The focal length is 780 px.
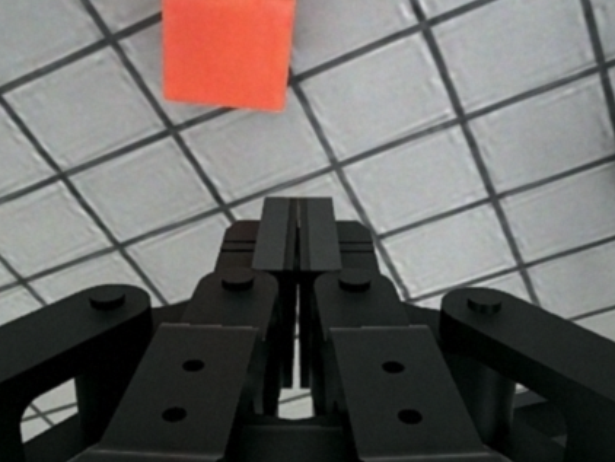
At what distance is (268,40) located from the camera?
211 mm

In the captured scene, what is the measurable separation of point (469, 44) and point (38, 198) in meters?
0.166

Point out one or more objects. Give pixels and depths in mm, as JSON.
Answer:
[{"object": "orange cube", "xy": [212, 50], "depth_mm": 214}]

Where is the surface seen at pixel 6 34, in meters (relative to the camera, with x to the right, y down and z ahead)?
(-0.097, -0.063, 0.249)

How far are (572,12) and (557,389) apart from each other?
0.584 feet

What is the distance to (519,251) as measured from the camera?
1.008ft

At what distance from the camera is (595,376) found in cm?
9.4

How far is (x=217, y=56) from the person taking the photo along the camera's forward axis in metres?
0.215

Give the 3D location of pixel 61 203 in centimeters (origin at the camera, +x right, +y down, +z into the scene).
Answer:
(-9.3, -1.0, 29.4)

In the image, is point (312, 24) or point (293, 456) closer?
point (293, 456)

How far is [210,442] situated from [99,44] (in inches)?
7.98

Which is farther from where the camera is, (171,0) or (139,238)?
(139,238)

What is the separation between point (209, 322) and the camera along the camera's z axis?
0.345 ft

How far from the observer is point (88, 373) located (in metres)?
0.108

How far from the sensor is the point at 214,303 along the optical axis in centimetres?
11.0

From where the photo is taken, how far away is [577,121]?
26.8 cm

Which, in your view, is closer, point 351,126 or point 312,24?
point 312,24

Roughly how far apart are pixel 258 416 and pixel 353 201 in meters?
0.206
